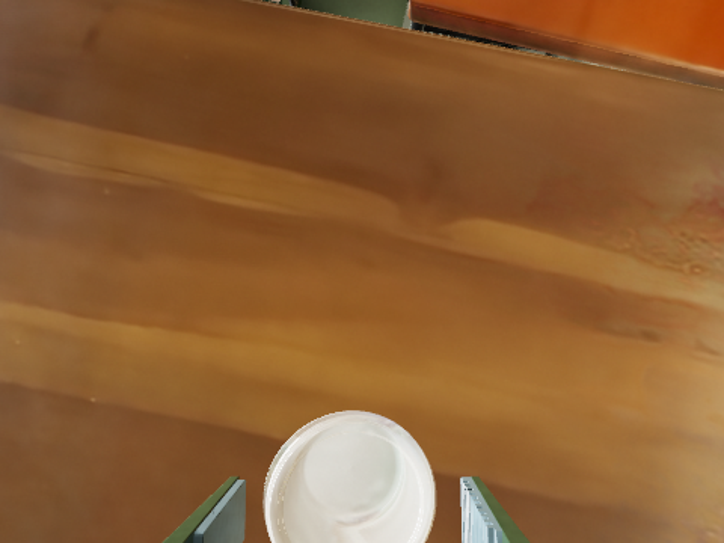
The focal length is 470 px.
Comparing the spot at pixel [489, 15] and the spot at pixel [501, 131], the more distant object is the spot at pixel [489, 15].
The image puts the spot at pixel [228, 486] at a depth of 17.5 centimeters.
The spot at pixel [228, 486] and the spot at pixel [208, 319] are 9.6 centimeters apart.
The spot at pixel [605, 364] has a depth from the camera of 23.9 centimeters.
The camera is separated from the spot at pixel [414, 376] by 24.2 centimeters.
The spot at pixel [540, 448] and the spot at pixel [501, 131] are 16.9 centimeters apart.
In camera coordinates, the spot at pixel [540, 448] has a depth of 23.6 centimeters.
